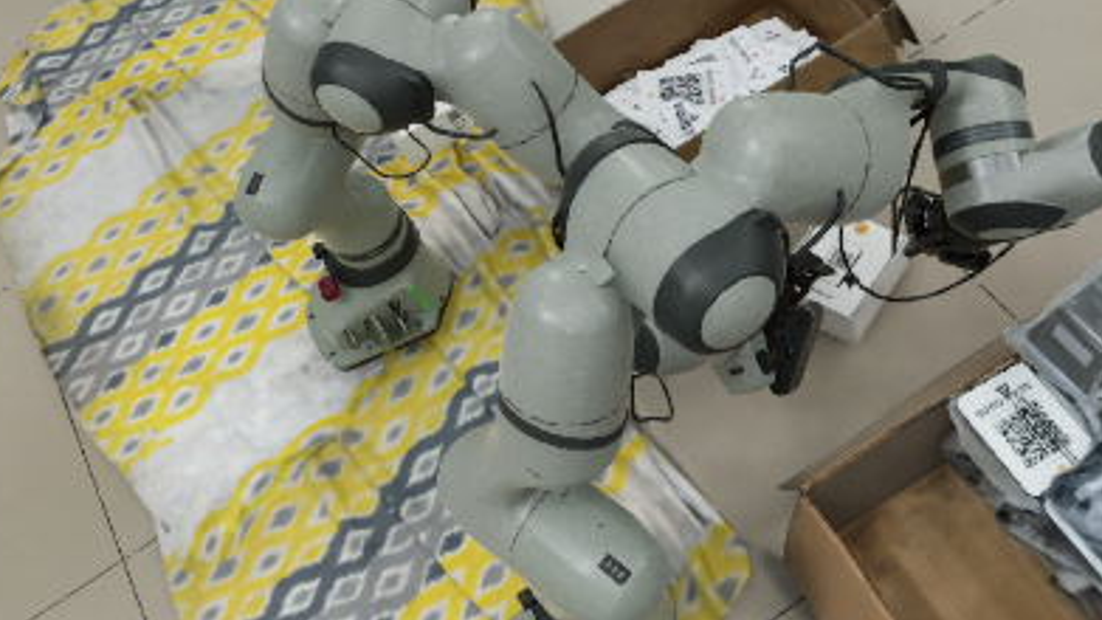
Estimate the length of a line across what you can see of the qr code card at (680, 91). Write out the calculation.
Physical size: about 14.7 cm
Endpoints: (639, 97), (732, 84)
Size in the image = sqrt((732 - 639)^2 + (97 - 84)^2) = 94 px
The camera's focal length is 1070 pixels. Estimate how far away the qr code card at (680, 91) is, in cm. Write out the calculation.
Depth = focal length * physical size / size in the image = 1070 * 14.7 / 94 = 167.3 cm
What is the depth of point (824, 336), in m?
1.479
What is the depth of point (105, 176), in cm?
188.3
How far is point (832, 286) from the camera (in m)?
1.433
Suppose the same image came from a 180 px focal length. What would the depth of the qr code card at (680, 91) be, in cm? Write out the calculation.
Depth = focal length * physical size / size in the image = 180 * 14.7 / 94 = 28.1 cm
